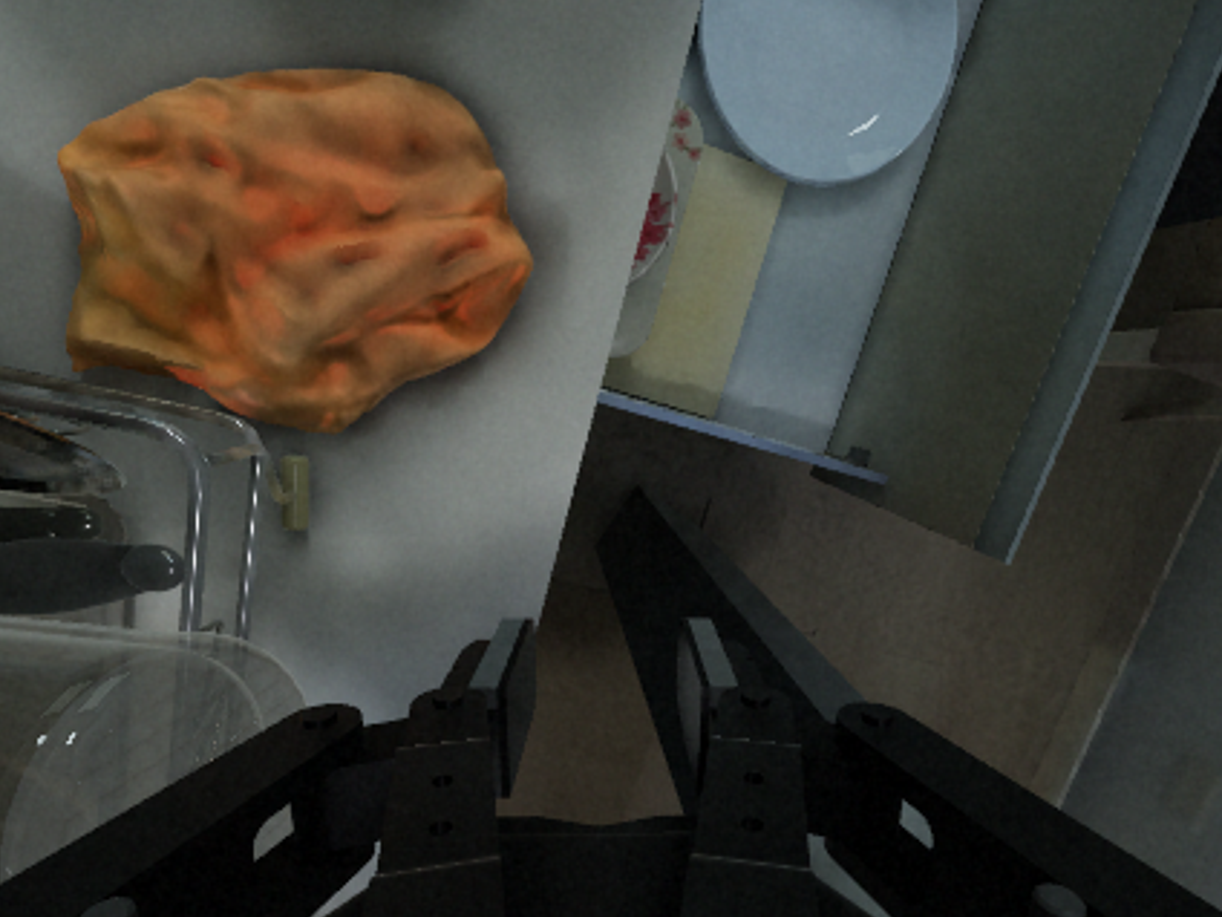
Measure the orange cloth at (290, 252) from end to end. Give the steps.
Actual size ≈ 19.7 cm
Edges: (80, 262), (524, 241)
Size in the image = √((524 − 80)² + (262 − 241)²) = 444 px
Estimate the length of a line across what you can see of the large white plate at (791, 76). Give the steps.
Actual size ≈ 25.8 cm
Edges: (701, 24), (956, 24)
Size in the image = 956 − 701 = 255 px
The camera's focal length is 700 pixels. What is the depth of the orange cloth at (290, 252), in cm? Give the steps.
Distance = focal length × actual size / size in the image = 700 × 19.7 / 444 = 31.1 cm
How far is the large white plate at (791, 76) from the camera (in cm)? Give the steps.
Distance = focal length × actual size / size in the image = 700 × 25.8 / 255 = 70.8 cm
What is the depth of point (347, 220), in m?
0.315
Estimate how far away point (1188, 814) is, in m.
1.300
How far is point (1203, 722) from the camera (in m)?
1.309
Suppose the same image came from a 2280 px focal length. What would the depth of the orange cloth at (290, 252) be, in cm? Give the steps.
Distance = focal length × actual size / size in the image = 2280 × 19.7 / 444 = 101.2 cm
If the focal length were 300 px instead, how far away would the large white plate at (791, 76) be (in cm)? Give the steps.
Distance = focal length × actual size / size in the image = 300 × 25.8 / 255 = 30.4 cm
